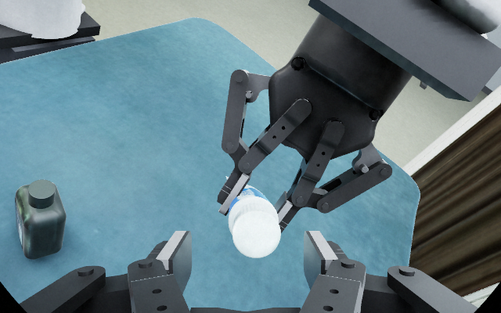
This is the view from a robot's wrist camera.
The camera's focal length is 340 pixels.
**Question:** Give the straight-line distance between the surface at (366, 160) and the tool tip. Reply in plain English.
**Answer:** approx 126 mm

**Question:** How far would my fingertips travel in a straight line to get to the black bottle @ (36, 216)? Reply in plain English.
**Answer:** Something like 234 mm.

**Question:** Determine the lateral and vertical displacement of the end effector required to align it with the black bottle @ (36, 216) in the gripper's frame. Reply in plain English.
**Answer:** You'd move 189 mm left and 22 mm down.

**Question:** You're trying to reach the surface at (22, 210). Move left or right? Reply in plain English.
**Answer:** I'm going with left.

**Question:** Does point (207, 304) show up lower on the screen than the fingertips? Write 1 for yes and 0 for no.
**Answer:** 1.

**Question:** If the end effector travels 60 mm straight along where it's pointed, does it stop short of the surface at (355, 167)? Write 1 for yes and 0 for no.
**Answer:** 1

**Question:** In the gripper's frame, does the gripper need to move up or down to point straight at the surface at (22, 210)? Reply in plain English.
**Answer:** The gripper should go down.

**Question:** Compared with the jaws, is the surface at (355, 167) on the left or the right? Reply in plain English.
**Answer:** Confirmed: right.

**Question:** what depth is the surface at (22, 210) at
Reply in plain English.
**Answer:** I'd estimate 303 mm.

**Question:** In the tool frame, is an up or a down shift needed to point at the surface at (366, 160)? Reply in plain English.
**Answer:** You'd move up.

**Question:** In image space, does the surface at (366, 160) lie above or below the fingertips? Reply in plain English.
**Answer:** In the picture, the surface at (366, 160) is above the fingertips.

